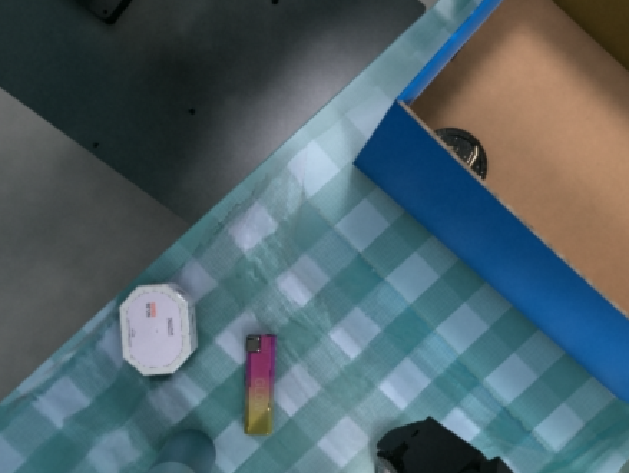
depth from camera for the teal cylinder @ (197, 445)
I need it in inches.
The camera is 8.9 inches from the teal cylinder @ (197, 445).
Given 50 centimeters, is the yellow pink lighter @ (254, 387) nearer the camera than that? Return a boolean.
true
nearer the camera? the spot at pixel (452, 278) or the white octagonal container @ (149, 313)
Looks like the white octagonal container @ (149, 313).
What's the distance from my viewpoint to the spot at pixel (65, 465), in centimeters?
I'd estimate 23.4 centimeters.
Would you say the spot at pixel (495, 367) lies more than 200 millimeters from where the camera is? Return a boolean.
true
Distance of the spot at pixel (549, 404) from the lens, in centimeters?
It's roughly 28.2 centimeters from the lens.
